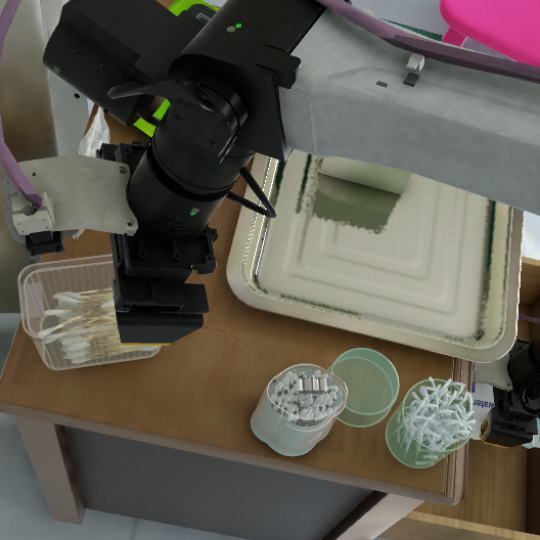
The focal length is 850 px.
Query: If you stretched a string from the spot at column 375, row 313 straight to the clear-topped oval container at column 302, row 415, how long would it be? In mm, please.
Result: approximately 171 mm
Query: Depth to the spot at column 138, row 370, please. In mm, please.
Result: approximately 717 mm
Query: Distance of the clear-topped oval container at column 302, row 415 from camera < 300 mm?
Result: no
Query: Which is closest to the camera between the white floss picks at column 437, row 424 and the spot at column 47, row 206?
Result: the spot at column 47, row 206
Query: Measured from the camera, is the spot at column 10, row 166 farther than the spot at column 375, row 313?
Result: no
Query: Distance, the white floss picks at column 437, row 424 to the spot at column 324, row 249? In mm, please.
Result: approximately 208 mm
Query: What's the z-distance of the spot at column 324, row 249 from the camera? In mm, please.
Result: approximately 794 mm
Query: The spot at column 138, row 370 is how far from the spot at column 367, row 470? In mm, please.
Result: approximately 208 mm
